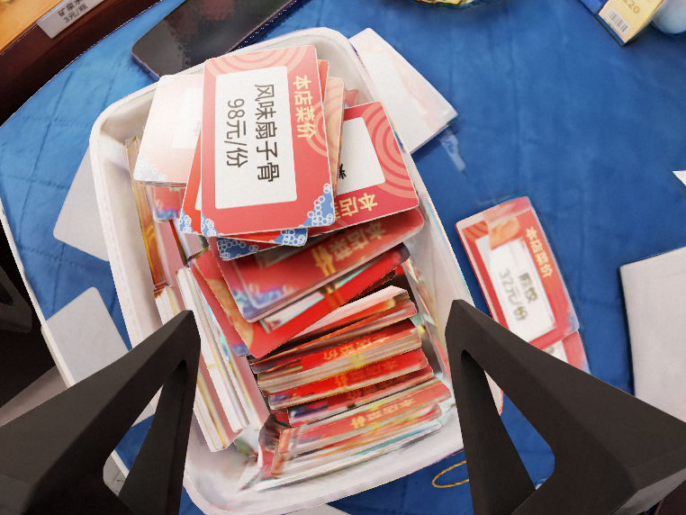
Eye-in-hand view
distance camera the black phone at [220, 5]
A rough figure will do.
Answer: 11 in, roughly.
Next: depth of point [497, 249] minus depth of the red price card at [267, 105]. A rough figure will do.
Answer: 3 in.
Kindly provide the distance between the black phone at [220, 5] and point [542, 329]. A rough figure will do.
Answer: ~13 in
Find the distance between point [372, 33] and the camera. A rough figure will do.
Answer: Depth: 10 in.
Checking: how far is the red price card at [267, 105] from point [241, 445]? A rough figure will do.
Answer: My estimate is 7 in.
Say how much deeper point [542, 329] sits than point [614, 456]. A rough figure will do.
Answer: Close to 8 in.
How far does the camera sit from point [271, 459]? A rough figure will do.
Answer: Roughly 8 in.
